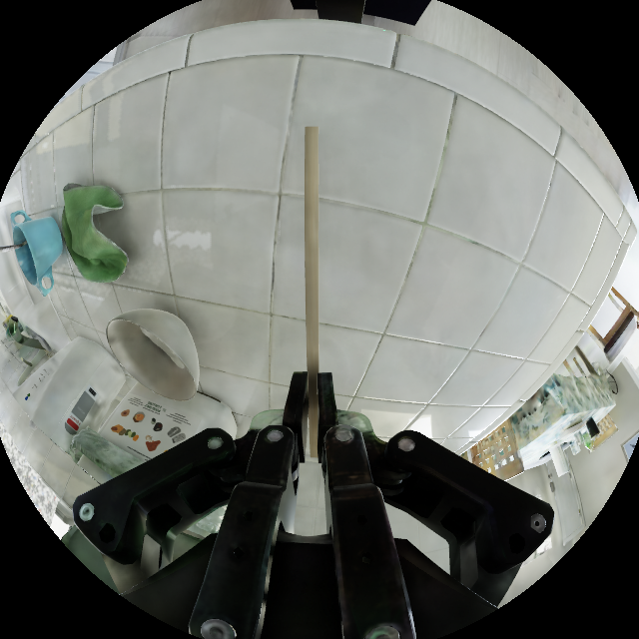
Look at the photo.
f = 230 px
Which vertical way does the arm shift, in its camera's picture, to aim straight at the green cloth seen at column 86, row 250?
up

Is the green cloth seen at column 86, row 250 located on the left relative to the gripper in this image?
yes

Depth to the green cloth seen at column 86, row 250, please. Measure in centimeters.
approx. 14.5 centimetres

